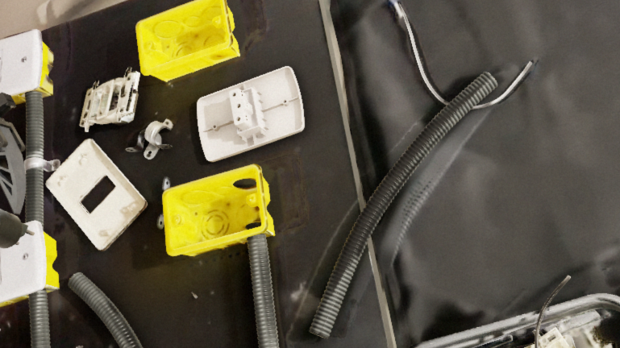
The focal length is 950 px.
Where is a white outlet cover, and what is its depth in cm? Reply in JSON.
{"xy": [223, 134], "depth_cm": 102.5}
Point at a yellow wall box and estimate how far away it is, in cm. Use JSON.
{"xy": [164, 46], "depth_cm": 109.5}
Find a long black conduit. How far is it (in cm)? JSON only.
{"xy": [449, 120], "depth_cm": 93.7}
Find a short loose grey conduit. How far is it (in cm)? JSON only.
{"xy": [127, 333], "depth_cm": 96.5}
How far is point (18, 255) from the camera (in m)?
1.004
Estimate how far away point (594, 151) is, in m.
0.903
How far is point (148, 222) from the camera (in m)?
1.023
